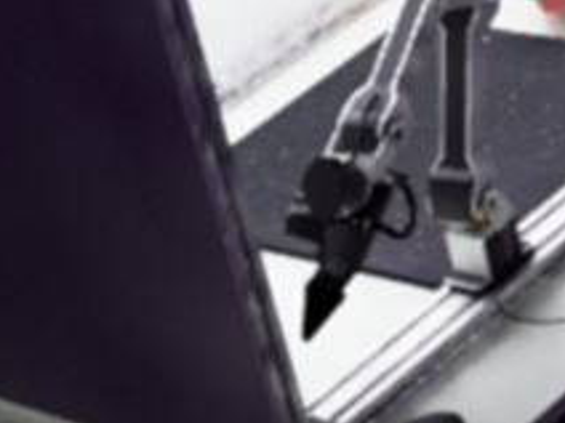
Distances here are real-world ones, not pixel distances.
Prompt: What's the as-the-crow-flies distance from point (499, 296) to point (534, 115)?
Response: Roughly 0.51 meters in a straight line.

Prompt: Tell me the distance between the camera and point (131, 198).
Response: Roughly 3.17 meters from the viewpoint.

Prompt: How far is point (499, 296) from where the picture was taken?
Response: Approximately 3.46 meters.

